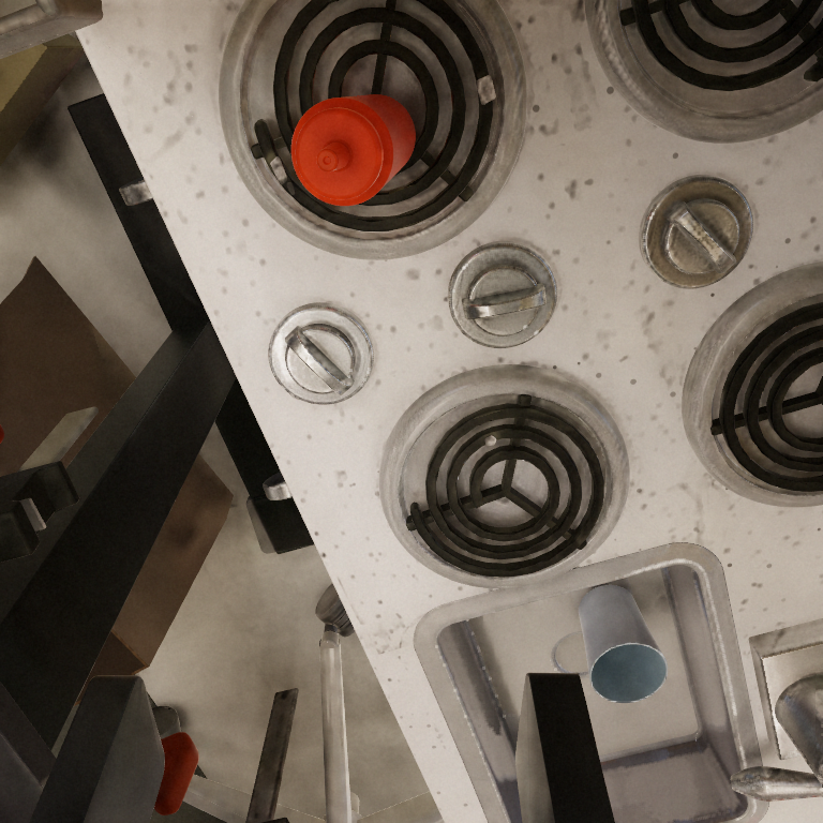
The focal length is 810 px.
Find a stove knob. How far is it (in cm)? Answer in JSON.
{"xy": [333, 367], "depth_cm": 39.8}
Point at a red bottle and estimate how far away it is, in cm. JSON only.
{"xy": [326, 159], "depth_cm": 25.1}
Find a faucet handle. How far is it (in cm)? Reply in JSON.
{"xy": [761, 786], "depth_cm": 49.7}
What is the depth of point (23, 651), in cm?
46.8
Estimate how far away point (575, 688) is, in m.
0.11
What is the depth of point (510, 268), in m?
0.38
